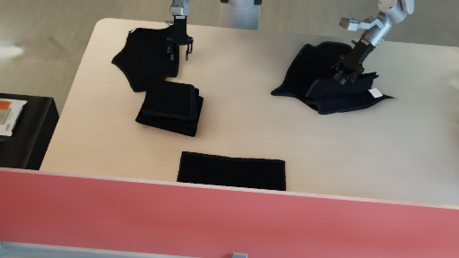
Tell me how wide the folded black towel at (167, 99) is. Measure in meters. Leave out the unit. 0.16
Could you estimate how far the black towel at (321, 93) is from the camera in meters? Leave out the unit. 1.68
For the log: distance between the black towel at (321, 93) and the folded black towel at (167, 99) in meters? Leave out the unit. 0.49
